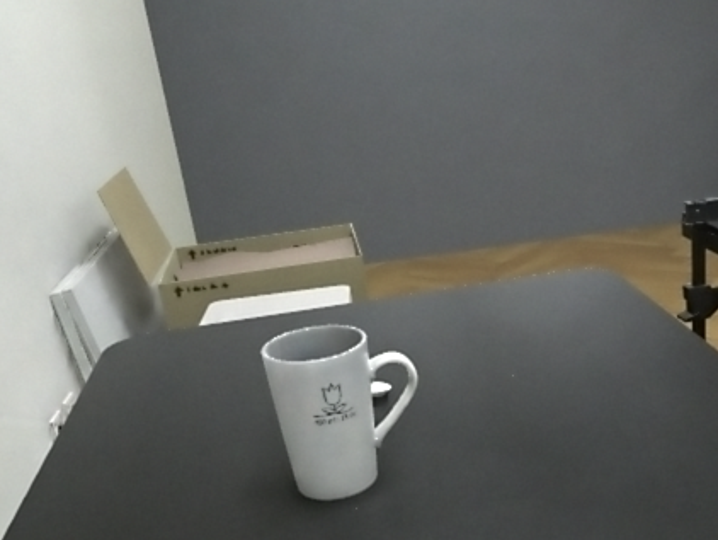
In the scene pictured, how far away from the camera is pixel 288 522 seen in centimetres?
74.1

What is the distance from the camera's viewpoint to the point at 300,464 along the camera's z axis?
76.2cm

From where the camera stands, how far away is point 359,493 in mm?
768

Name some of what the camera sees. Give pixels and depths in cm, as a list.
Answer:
- white mug (322, 414): 73.6 cm

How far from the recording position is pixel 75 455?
934mm

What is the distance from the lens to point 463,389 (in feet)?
3.111

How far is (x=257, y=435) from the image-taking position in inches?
36.02
